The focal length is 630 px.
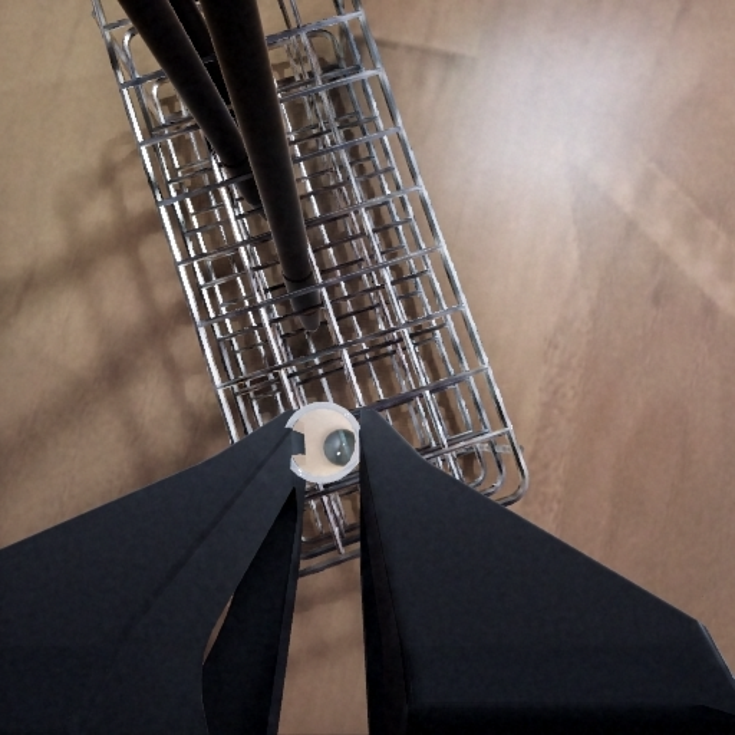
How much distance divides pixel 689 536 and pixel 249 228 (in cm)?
16.9

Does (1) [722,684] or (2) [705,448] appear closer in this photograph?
(1) [722,684]

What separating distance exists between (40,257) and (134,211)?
0.03m

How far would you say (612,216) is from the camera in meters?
0.21

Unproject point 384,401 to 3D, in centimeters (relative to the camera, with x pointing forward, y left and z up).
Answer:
(14.5, -0.4, -0.8)

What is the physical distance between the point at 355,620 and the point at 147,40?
0.16m

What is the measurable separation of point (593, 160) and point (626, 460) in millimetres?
100

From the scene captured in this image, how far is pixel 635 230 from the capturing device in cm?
20.9

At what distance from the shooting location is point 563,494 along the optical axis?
19.8 cm

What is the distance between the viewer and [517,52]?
0.706ft

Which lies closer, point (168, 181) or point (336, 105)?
point (168, 181)

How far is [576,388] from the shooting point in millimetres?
202

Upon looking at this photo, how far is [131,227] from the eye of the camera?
0.674 feet

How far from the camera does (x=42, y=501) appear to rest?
0.20m

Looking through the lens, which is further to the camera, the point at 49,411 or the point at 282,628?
the point at 49,411

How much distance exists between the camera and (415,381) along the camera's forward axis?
0.20 meters

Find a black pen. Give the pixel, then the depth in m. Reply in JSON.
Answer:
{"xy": [226, 20], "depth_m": 0.086}

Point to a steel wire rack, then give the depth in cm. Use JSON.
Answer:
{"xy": [450, 450], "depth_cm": 14.4}

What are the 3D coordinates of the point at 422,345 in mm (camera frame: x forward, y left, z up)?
(203, -18, 7)
